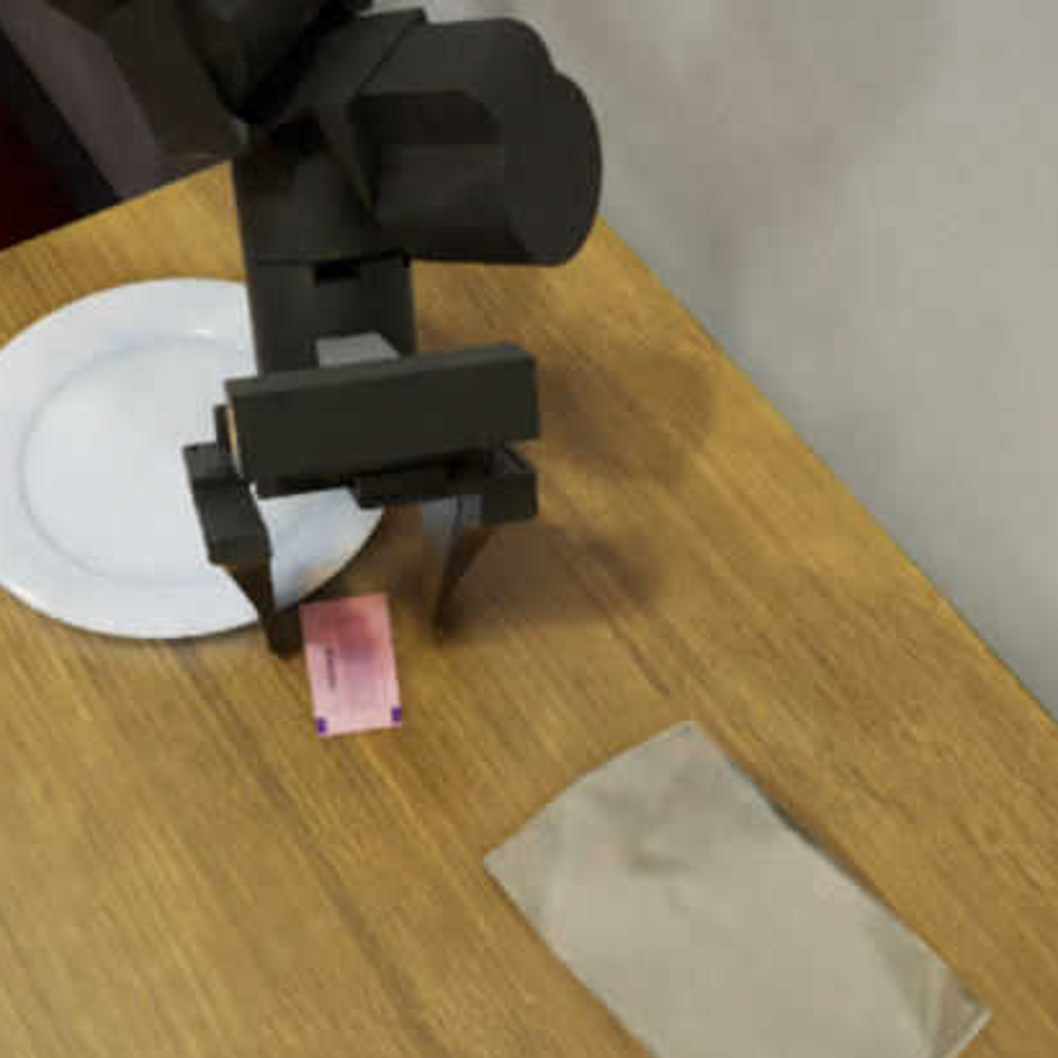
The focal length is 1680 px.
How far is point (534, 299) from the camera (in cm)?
76.5
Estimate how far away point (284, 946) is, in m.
0.602
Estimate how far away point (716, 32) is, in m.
0.693
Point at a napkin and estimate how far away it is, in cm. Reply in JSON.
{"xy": [619, 886], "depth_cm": 61.2}
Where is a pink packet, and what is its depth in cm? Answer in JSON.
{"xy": [341, 626], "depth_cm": 66.9}
